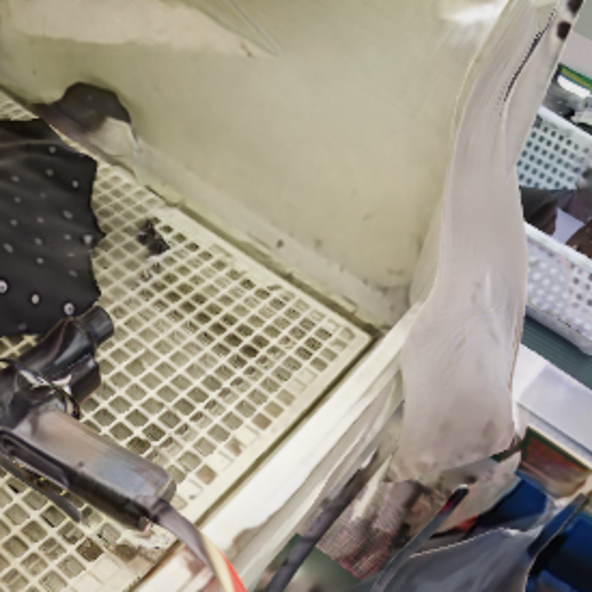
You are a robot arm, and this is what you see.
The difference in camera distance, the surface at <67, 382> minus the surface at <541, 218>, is -43 cm.
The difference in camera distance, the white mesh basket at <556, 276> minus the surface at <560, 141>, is -19 cm.
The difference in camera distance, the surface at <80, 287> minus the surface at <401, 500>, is -30 cm.
